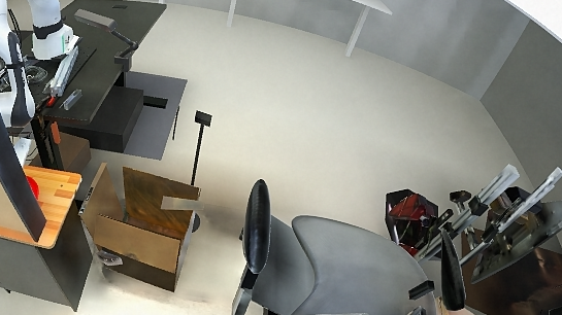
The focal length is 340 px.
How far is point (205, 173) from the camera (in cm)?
191.7
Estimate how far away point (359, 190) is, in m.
2.098
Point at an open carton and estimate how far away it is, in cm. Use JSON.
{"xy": [141, 246], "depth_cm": 124.2}
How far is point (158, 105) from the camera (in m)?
2.163
